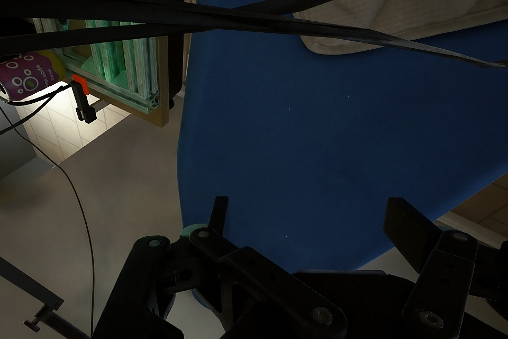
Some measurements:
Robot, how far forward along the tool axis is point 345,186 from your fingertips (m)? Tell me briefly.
Roughly 0.177 meters.
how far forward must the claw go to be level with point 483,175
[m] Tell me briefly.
Estimated 0.110 meters.
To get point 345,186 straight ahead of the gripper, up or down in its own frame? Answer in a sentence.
To aim directly at point 345,186, the end effector must shift, in its own frame, down.
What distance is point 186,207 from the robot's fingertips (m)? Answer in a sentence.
The fingertips are 0.422 meters from point 186,207.
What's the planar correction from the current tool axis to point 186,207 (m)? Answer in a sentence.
Aligning the claw with point 186,207 in the gripper's own frame takes 0.158 meters to the left and 0.182 meters down.
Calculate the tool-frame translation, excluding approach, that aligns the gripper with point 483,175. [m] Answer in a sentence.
The in-plane displacement from the gripper axis to point 483,175 amounts to 0.191 meters to the right and 0.020 meters down.
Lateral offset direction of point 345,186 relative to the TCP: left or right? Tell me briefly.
Should be right.
